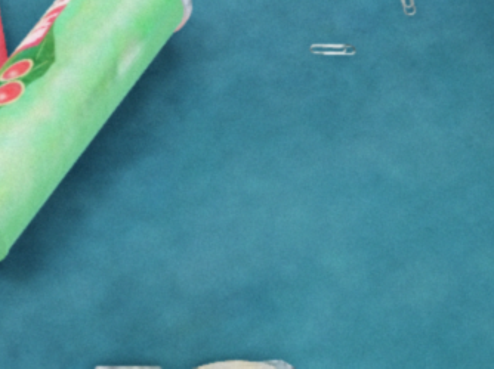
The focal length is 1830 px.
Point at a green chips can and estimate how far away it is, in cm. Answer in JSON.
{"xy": [92, 21], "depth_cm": 105.3}
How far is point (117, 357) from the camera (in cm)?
99.9
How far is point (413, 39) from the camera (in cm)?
112.9
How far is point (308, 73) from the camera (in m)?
1.114
